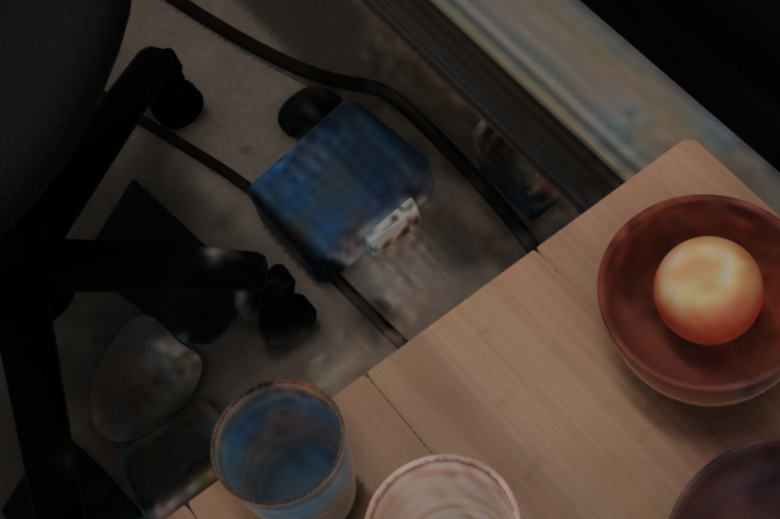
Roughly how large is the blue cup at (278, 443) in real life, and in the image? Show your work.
Real span: about 10.5 cm
Edges: (230, 402), (352, 505)
Apparent span = sqrt((352 - 230)^2 + (505 - 402)^2) = 160 px
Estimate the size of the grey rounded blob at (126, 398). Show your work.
Real span: about 12.6 cm
Edges: (98, 432), (176, 339)
Apparent span = sqrt((176 - 98)^2 + (432 - 339)^2) = 121 px
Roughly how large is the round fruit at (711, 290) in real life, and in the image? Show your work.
Real span: about 7.0 cm
Edges: (653, 290), (763, 290)
Apparent span = 763 - 653 = 110 px
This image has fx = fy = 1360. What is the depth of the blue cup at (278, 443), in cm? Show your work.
Depth = focal length * real span / apparent span = 1360 * 10.5 / 160 = 89.2 cm
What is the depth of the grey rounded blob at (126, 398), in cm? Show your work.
Depth = focal length * real span / apparent span = 1360 * 12.6 / 121 = 141.6 cm
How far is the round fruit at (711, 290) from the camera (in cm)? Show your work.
Depth = focal length * real span / apparent span = 1360 * 7.0 / 110 = 86.5 cm
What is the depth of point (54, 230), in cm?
140.3
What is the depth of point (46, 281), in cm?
137.1
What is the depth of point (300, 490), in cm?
89.1
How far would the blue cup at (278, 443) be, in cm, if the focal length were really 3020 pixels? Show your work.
Depth = focal length * real span / apparent span = 3020 * 10.5 / 160 = 198.2 cm
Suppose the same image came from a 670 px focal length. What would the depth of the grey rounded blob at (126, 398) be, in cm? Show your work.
Depth = focal length * real span / apparent span = 670 * 12.6 / 121 = 69.8 cm
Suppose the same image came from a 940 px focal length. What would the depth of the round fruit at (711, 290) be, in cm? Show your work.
Depth = focal length * real span / apparent span = 940 * 7.0 / 110 = 59.8 cm
